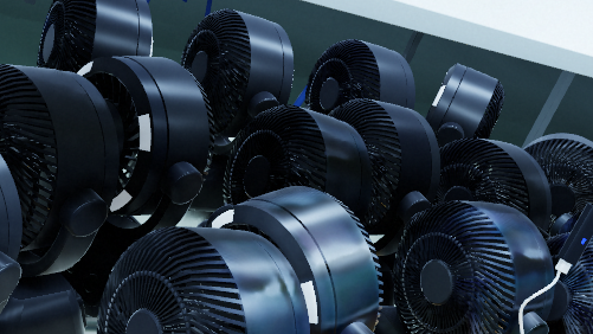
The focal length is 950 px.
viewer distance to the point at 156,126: 1.00 m
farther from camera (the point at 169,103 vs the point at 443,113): the point at 443,113
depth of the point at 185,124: 1.02 m
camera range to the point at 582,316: 1.05 m
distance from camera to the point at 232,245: 0.77 m
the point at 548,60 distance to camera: 0.84 m
